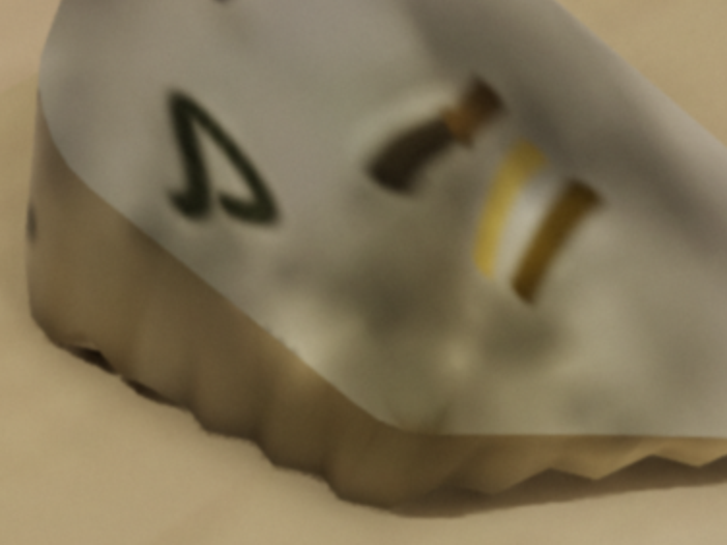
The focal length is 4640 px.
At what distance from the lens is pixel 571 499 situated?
0.601 m

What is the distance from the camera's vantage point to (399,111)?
600 mm

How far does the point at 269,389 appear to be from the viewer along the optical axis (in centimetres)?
58.3

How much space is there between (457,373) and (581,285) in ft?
0.096

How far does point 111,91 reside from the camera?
579 millimetres

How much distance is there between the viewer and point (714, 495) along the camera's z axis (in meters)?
0.609

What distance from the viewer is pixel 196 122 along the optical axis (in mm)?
584

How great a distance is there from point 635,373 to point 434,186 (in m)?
0.036

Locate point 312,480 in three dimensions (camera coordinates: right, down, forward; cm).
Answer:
(-0.7, 2.6, 59.2)

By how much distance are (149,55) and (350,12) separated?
0.034m

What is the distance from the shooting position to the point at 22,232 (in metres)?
0.613

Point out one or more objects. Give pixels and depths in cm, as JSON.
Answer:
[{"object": "wrapper", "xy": [393, 113], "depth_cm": 60.0}]

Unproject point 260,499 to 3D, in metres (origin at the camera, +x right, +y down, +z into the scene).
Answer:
(-0.013, 0.029, 0.587)

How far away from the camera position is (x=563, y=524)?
0.597 m
